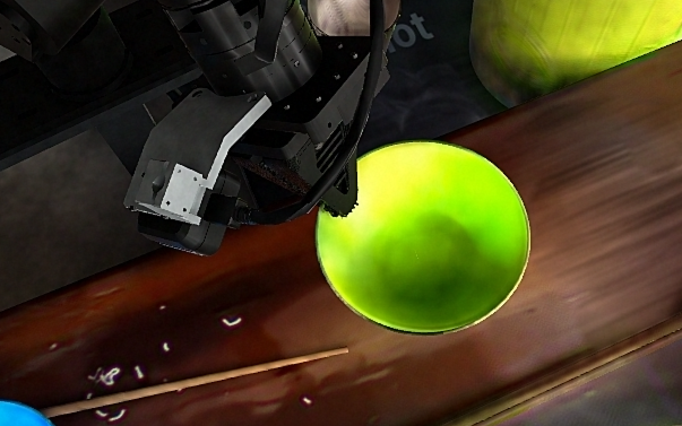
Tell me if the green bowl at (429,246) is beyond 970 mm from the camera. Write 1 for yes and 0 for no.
0
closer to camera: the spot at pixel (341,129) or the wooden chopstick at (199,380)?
The spot at pixel (341,129).
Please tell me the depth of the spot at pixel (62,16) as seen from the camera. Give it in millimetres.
Around 435 mm.
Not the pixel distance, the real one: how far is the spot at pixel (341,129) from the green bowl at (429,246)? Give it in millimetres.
Around 101 mm.
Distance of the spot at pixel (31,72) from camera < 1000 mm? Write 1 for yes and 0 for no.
1
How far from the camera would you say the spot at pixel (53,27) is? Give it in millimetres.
Around 433 mm.
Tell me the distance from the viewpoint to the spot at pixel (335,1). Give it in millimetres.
Around 743 mm.
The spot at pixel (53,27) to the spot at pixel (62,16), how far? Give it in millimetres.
Around 9 mm.
